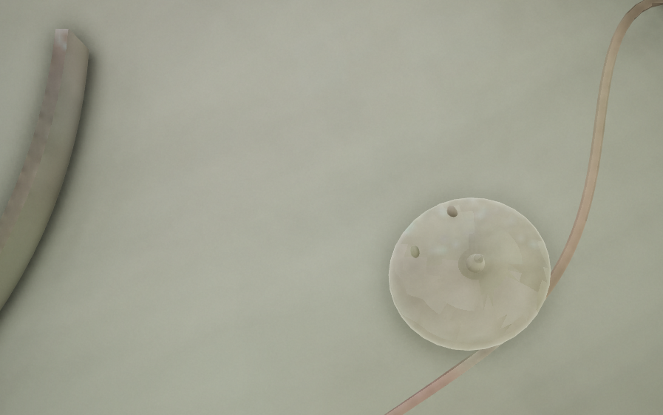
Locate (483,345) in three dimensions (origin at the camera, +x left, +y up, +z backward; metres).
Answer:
(-0.045, -0.040, -0.234)

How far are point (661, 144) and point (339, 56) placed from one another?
12.3 cm

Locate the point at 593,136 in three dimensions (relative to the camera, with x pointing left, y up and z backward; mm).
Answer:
(-96, 26, -292)

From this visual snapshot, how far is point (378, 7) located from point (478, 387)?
0.487ft

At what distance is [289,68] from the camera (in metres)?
0.308

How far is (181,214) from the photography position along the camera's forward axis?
29.9cm

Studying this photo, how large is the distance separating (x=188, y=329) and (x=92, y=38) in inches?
4.86

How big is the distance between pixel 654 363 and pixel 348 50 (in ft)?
0.518

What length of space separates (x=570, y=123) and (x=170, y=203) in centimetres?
15.2

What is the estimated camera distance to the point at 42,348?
292 mm

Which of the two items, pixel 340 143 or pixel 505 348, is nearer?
pixel 505 348

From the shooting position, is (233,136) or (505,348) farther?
(233,136)

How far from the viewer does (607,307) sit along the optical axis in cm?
28.0

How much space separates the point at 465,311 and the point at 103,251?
0.144 m

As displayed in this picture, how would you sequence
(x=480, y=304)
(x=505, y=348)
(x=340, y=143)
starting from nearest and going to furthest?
(x=480, y=304), (x=505, y=348), (x=340, y=143)

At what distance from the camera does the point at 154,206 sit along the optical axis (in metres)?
0.300

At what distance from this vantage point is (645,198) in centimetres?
28.7

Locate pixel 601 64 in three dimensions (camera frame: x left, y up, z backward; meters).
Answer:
(-0.101, 0.053, -0.299)

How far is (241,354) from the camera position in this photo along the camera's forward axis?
0.938 ft

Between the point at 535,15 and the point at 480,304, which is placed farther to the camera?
the point at 535,15

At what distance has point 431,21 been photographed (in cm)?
30.8

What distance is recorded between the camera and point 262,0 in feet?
1.034

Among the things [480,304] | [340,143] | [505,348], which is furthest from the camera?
[340,143]
